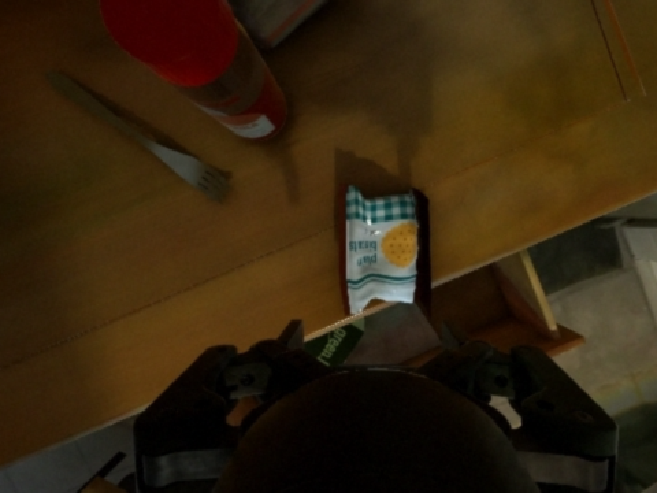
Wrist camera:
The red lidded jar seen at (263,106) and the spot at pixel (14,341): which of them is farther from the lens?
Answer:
spot at pixel (14,341)
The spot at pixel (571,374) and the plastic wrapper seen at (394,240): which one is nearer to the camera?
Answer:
plastic wrapper seen at (394,240)
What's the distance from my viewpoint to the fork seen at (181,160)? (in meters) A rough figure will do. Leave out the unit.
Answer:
0.28
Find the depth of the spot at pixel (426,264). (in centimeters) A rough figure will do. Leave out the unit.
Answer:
25
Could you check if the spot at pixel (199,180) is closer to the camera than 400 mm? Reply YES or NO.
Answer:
YES
